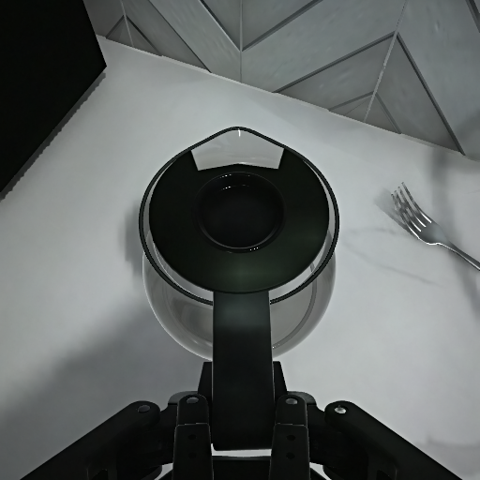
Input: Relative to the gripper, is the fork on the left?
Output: no
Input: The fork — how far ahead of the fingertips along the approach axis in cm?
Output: 17.8
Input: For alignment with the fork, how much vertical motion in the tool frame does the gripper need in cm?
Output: up by 5.7
